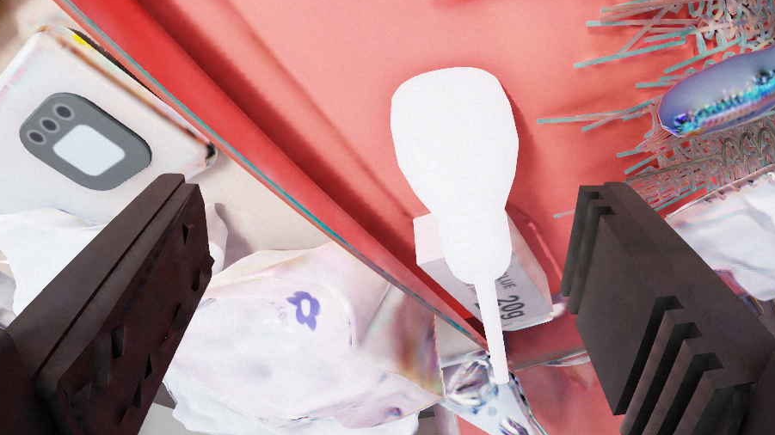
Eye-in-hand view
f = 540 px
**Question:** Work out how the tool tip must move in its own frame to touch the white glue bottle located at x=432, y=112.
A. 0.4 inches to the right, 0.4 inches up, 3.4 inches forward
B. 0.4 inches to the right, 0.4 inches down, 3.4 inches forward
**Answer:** B.

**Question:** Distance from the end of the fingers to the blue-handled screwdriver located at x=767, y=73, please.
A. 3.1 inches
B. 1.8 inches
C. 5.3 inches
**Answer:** C.

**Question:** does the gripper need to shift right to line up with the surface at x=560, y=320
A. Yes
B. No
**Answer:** A.

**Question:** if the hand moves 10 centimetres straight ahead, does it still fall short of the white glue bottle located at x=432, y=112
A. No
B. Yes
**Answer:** A.

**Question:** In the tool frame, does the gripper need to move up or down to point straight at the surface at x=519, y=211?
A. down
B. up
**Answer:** A.

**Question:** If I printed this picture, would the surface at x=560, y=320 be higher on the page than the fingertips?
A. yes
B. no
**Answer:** B.

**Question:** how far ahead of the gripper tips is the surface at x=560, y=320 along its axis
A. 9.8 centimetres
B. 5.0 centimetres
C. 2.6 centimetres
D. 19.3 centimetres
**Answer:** D.

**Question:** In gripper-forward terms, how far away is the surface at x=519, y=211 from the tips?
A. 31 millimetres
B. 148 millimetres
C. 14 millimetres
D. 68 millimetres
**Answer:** B.

